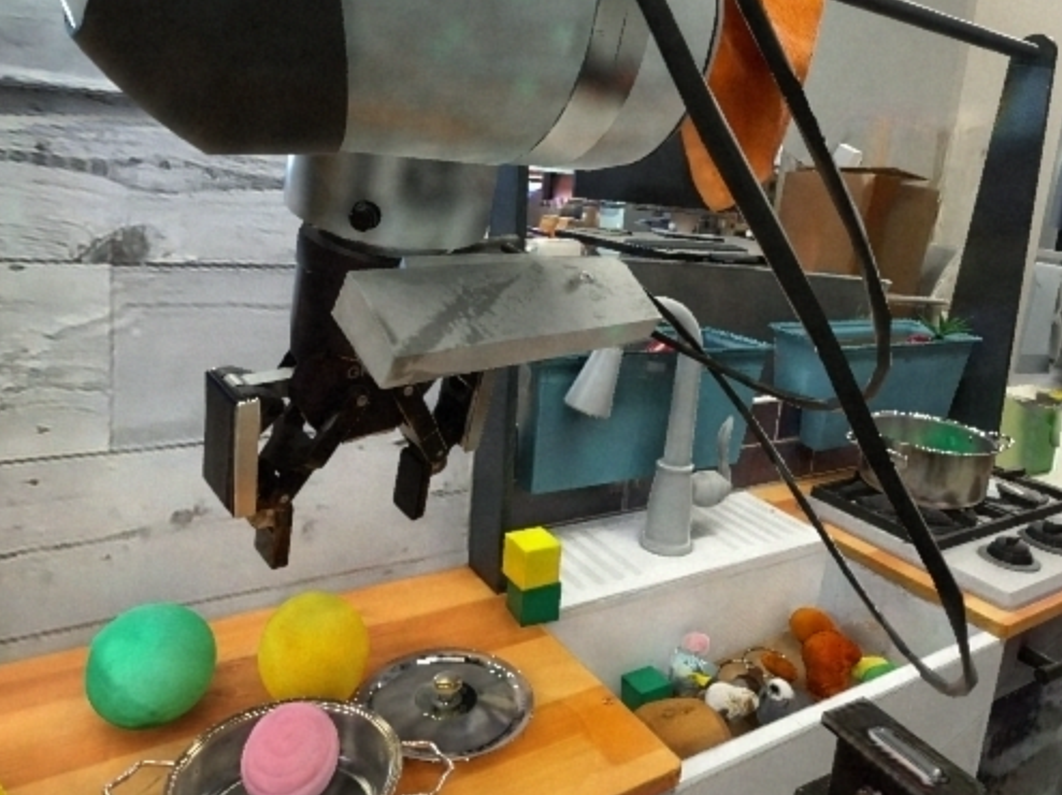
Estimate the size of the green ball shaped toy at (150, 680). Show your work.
Actual size ≈ 6.0 cm
Endpoints: (150, 604), (150, 728)
Size in pixels = 728 - 604 = 124 px
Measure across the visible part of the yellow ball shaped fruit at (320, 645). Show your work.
Actual size ≈ 5.6 cm
Endpoints: (260, 645), (369, 645)
Size in pixels = 369 - 260 = 109 px
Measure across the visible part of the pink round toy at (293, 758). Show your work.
Actual size ≈ 4.1 cm
Endpoints: (249, 736), (330, 777)
Size in pixels = √((330 - 249)² + (777 - 736)²) = 91 px
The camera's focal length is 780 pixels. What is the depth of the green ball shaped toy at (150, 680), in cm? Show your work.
Depth = focal length · actual size / size in pixels = 780 · 6.0 / 124 = 37.7 cm
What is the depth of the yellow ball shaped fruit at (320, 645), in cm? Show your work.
Depth = focal length · actual size / size in pixels = 780 · 5.6 / 109 = 40.1 cm
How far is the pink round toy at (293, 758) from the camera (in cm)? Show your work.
Depth = focal length · actual size / size in pixels = 780 · 4.1 / 91 = 35.1 cm
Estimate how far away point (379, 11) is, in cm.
17.3
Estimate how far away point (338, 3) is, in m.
0.166
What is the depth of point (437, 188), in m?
0.305
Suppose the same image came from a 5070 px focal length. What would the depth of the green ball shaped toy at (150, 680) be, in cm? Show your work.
Depth = focal length · actual size / size in pixels = 5070 · 6.0 / 124 = 245.3 cm
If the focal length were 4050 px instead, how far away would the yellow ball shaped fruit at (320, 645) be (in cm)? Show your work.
Depth = focal length · actual size / size in pixels = 4050 · 5.6 / 109 = 208.1 cm
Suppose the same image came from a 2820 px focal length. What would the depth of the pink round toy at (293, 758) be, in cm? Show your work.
Depth = focal length · actual size / size in pixels = 2820 · 4.1 / 91 = 127.1 cm
